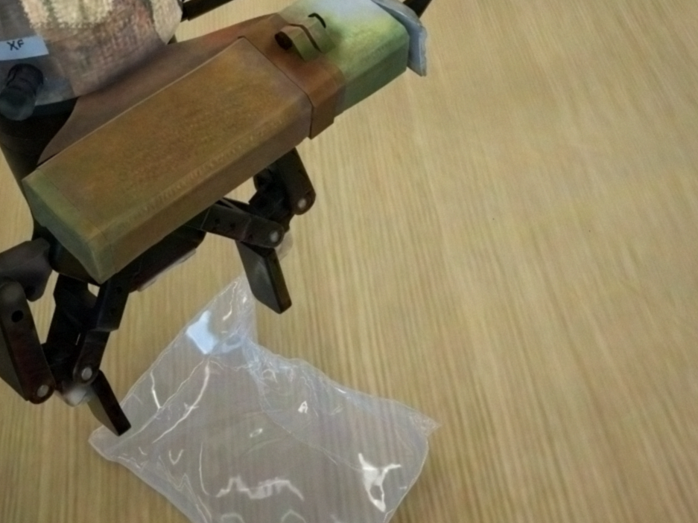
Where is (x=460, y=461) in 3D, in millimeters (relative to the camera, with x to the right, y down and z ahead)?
(53, 94, 602)

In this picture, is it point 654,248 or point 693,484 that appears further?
point 654,248

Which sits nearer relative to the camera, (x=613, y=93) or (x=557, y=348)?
(x=557, y=348)

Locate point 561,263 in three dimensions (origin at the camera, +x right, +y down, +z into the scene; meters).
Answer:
(0.114, 0.001, 0.684)

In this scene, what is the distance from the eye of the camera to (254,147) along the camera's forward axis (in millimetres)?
403

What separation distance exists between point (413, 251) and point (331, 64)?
1.012 ft

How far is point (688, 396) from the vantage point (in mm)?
600

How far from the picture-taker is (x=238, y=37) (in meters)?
0.43

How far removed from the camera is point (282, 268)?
2.400 feet

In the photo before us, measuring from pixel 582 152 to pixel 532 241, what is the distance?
0.260 feet

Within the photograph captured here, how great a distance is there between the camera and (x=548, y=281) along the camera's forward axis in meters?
0.68

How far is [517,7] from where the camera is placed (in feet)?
2.88

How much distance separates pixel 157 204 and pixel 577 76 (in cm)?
47.5

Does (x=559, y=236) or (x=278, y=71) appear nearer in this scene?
(x=278, y=71)

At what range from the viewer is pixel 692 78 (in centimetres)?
77.7

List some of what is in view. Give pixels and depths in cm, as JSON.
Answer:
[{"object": "plastic bag", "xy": [243, 477], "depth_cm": 58.5}]

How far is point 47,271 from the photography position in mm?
487

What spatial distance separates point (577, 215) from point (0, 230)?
0.37 metres
